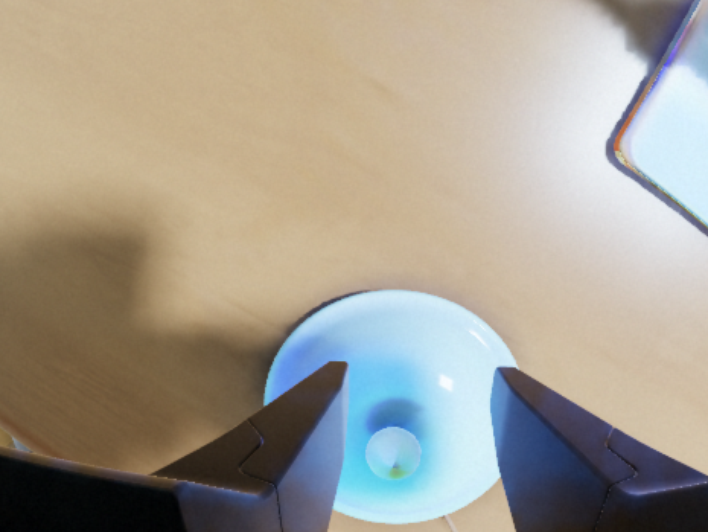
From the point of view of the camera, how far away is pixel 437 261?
0.613 feet

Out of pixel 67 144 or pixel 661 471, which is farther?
pixel 67 144

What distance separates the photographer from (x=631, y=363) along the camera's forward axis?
7.34 inches

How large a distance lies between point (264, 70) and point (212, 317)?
0.315ft

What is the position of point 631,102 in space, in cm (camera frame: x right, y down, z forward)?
(10.4, -6.4, 17.0)

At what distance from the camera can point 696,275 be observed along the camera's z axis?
0.585ft

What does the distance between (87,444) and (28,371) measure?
0.04 m

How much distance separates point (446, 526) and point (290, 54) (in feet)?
0.67

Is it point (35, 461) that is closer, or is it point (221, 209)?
point (35, 461)

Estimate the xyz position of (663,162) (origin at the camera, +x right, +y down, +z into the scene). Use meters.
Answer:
(0.115, -0.040, 0.166)

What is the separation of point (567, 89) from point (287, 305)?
133 mm

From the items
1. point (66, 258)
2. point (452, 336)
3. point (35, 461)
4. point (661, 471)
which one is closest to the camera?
point (35, 461)

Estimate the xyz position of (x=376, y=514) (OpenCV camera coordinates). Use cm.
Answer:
(0.8, 10.2, 19.6)

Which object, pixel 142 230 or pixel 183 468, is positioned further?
pixel 142 230

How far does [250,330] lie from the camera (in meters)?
0.20

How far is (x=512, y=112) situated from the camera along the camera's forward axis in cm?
17.6

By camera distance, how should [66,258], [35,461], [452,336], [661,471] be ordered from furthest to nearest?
[66,258]
[452,336]
[661,471]
[35,461]

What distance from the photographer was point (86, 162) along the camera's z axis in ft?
0.63

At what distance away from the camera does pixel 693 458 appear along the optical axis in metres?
0.19

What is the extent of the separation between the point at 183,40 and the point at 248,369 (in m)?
0.13

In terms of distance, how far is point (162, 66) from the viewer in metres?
0.18

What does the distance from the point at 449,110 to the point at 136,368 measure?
0.16 metres

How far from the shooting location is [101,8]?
182mm
